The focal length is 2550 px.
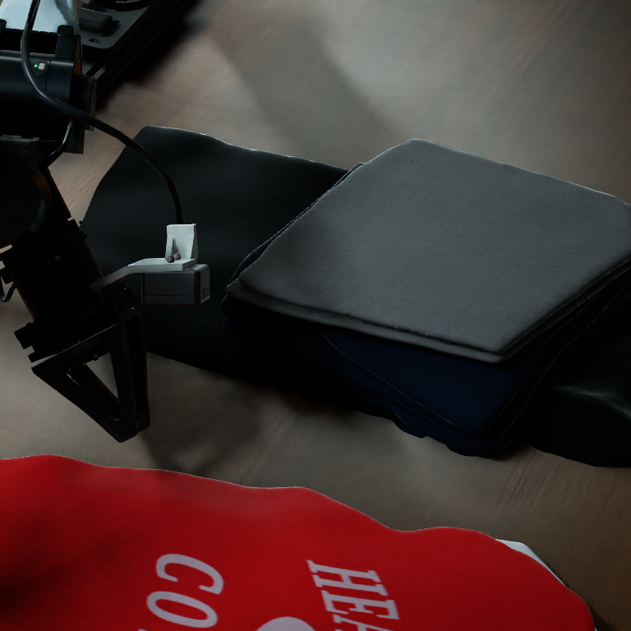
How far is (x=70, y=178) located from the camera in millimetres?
2134

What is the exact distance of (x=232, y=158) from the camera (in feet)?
7.065

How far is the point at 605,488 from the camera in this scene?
1.826 metres

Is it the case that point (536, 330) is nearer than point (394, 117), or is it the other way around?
point (536, 330)

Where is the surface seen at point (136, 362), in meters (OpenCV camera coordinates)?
(-0.126, 0.033, 1.798)

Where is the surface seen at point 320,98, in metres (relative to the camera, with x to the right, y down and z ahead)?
(0.004, -0.193, 2.266)

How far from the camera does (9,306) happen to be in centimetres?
197.7

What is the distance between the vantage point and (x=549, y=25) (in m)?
2.401

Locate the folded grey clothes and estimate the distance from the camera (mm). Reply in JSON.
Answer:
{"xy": [405, 244], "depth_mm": 1953}

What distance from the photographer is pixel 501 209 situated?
1996mm

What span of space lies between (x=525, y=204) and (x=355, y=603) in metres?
0.462

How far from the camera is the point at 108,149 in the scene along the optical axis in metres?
2.175

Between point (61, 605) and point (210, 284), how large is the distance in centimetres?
40.8

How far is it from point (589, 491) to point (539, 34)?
2.247 ft

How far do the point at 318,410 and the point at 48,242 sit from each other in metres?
0.260

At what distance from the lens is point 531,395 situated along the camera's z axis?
1875 millimetres

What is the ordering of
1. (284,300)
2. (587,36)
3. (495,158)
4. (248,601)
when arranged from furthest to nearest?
1. (587,36)
2. (495,158)
3. (284,300)
4. (248,601)

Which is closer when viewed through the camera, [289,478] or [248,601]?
[248,601]
